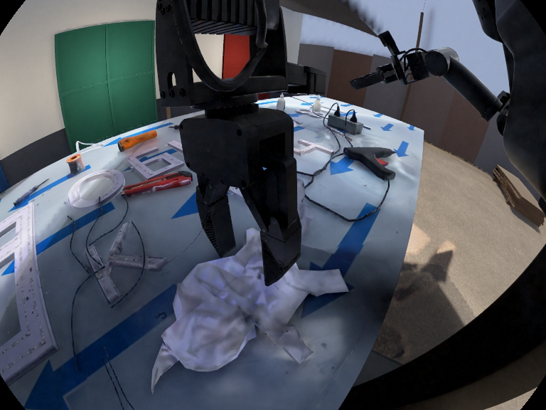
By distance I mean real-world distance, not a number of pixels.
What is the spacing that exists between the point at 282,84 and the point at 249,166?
84mm

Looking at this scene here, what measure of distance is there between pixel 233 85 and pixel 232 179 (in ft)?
0.21

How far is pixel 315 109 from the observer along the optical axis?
1.01 m

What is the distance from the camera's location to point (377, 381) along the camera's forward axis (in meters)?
0.51

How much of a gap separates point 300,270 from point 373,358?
35.51 inches

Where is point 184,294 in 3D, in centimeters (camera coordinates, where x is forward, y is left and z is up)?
(18.7, 8.4, -8.5)

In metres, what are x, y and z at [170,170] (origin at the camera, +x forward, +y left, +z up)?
(0.432, 0.218, 0.073)

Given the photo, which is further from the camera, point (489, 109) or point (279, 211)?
point (489, 109)

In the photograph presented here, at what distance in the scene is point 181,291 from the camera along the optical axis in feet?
0.63

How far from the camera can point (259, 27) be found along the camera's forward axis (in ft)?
0.33

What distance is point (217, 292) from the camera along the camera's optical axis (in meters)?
0.21

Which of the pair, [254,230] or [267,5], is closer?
[267,5]

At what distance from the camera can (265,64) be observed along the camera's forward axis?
0.555 ft

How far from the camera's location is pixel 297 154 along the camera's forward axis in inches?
21.71

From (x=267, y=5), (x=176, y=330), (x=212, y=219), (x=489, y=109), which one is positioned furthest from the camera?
(x=489, y=109)

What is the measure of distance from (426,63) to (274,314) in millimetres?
693

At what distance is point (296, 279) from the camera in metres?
0.25
